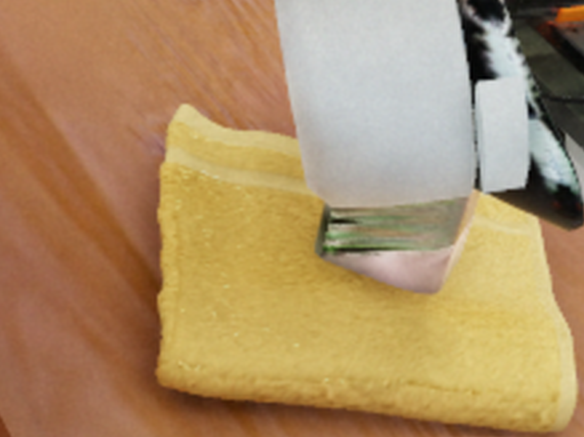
point-to-point distance the spot at pixel (86, 99)–the white curved shell seen at (428, 99)	27 cm
depth to the spot at pixel (356, 406)	55 cm
camera depth of the spot at pixel (556, 27)	93 cm
nearer the camera, the yellow towel seen at (489, 371) or the spot at pixel (524, 83)	the spot at pixel (524, 83)
the white curved shell seen at (428, 99) observed depth	47 cm
